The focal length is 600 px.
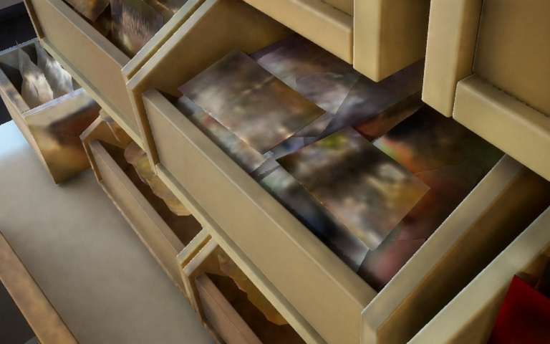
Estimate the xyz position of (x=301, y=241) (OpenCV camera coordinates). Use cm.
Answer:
(0.8, 2.2, 18.9)

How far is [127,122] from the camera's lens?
31.6 cm

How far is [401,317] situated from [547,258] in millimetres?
41

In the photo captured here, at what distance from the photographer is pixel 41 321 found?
0.911 ft

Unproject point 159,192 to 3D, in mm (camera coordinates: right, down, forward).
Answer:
(-73, 13, 378)

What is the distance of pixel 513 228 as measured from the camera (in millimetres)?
181

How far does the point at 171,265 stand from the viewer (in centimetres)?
39.9

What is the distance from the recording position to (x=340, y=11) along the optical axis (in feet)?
0.367

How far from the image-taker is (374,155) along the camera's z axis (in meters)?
0.212

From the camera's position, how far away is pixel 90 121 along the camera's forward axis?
483 mm

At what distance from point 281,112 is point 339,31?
0.417 feet

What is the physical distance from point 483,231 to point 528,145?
0.087 metres

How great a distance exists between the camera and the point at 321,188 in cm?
20.2

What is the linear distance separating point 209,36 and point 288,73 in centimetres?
4.0

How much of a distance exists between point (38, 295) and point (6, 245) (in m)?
0.044

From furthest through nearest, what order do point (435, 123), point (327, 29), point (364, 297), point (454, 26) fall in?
point (435, 123), point (364, 297), point (327, 29), point (454, 26)

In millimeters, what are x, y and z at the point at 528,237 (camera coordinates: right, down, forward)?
(66, 17, 155)

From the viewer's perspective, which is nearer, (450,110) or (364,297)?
(450,110)

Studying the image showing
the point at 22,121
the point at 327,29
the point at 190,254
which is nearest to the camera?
the point at 327,29

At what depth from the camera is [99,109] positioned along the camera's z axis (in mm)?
482

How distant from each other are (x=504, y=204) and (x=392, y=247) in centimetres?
3.9

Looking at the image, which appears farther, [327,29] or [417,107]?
[417,107]

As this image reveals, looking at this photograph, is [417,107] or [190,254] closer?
[417,107]
